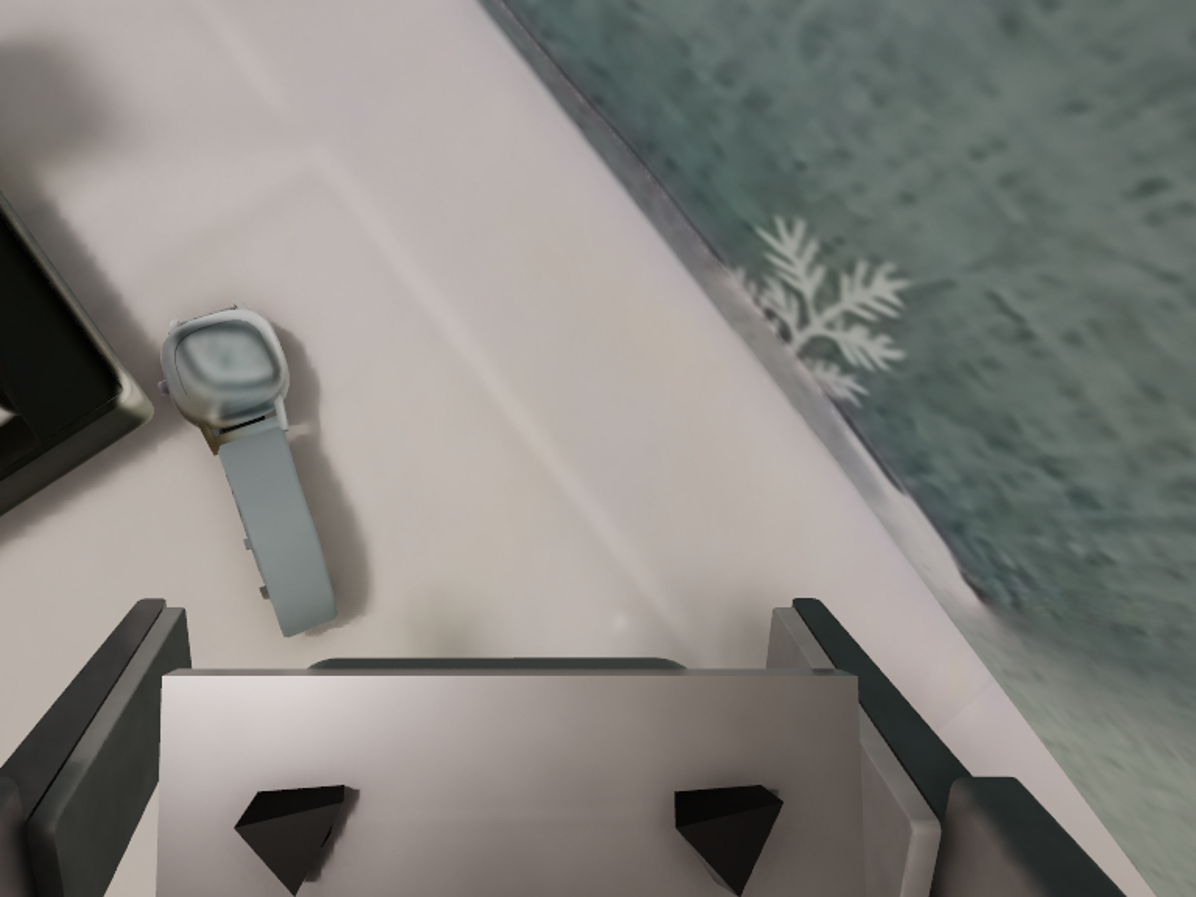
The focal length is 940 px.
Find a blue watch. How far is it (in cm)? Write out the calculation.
Pixel: (196, 357)
Opposite edges: (200, 316), (318, 625)
Apparent size = sqrt((318 - 200)^2 + (625 - 316)^2) = 331 px
Actual size: about 9.6 cm
Depth = focal length * actual size / apparent size = 940 * 9.6 / 331 = 27.3 cm
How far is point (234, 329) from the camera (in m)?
0.275
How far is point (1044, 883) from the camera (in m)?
0.082
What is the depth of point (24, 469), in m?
0.250
